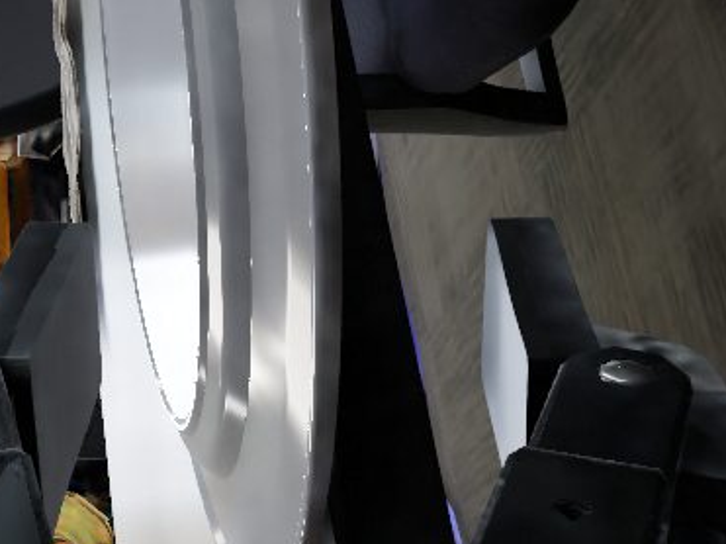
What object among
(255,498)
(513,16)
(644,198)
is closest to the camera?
(255,498)

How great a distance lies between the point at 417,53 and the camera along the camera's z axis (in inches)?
37.22

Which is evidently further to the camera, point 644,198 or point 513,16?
point 644,198

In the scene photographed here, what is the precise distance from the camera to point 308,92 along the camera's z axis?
0.168 metres

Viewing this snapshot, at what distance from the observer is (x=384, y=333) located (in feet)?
0.697

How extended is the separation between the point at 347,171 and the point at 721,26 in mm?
1325

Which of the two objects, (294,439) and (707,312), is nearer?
(294,439)

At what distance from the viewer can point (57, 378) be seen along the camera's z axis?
0.148 m

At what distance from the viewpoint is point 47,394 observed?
0.470ft

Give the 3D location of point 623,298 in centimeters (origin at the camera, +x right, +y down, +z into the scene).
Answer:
(31.9, 3.2, 176.9)

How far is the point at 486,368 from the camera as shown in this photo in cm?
17.2

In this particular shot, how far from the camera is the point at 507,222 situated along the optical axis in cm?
16.6

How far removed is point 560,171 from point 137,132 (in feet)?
5.514

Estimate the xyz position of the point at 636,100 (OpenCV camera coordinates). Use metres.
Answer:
(0.319, -0.200, 1.677)

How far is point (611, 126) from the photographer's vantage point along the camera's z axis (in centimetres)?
175.1

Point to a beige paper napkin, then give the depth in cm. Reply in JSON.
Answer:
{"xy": [73, 145], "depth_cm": 62.5}

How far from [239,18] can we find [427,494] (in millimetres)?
71
